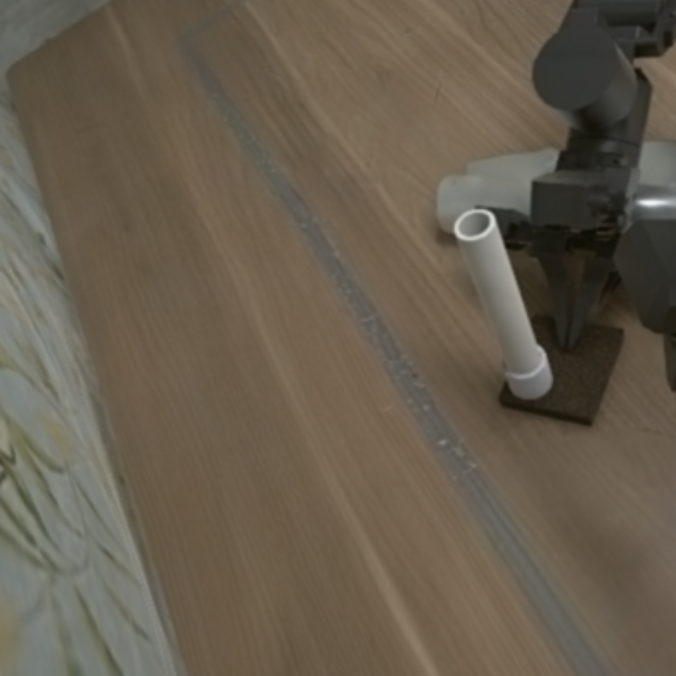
**Question:** Can you tell how far the point at <4, 464> is from the camera?
a: 39.7cm
b: 18.2cm
**Answer:** a: 39.7cm

**Question:** what depth is the white tube at <488, 256> at
a: 53.7cm
b: 33.5cm
**Answer:** a: 53.7cm

**Question:** Find the depth of the point at <448, 332>.
a: 131.0cm
b: 73.5cm
c: 415.5cm
d: 233.3cm
**Answer:** b: 73.5cm

**Question:** Which of these is closer to the viewer: the point at <554, 599> or the point at <400, 382>?
a: the point at <554, 599>
b: the point at <400, 382>
**Answer:** a: the point at <554, 599>

